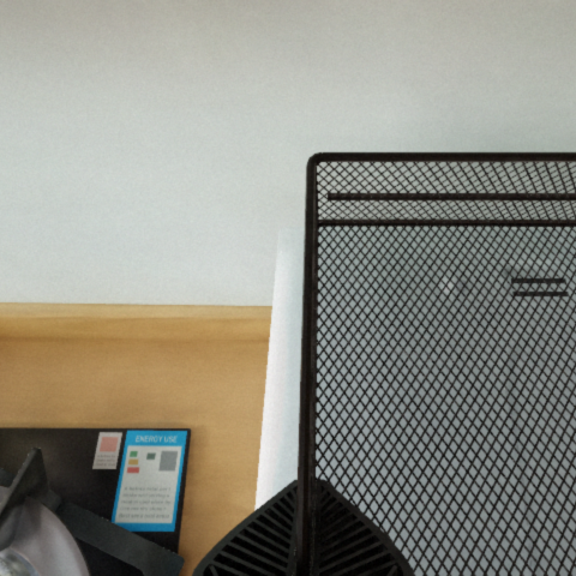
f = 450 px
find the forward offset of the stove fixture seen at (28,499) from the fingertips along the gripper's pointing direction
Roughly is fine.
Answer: Around 0.17 m forward.
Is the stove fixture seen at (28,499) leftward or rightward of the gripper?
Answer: left
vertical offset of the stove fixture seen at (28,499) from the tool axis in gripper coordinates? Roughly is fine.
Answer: The gripper should go 0.11 m down.
